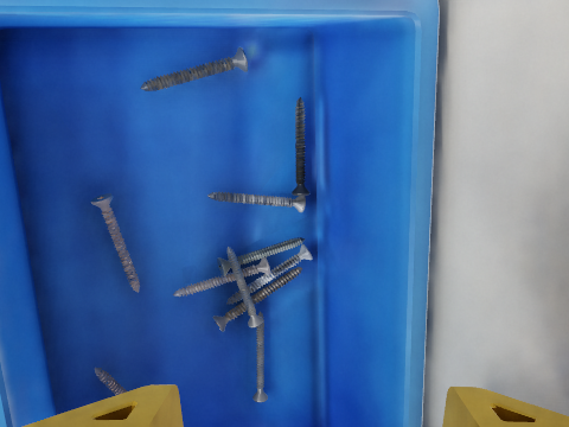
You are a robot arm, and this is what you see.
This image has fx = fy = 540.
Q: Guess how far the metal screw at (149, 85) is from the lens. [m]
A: Maybe 0.141 m.
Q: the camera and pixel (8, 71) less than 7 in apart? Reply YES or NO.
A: YES
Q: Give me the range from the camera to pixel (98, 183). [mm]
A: Estimated at 145 mm.
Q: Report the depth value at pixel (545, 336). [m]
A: The depth is 0.098 m.
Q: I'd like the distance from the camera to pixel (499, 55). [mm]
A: The depth is 102 mm.
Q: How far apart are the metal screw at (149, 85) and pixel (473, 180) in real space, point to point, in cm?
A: The distance is about 8.5 cm.
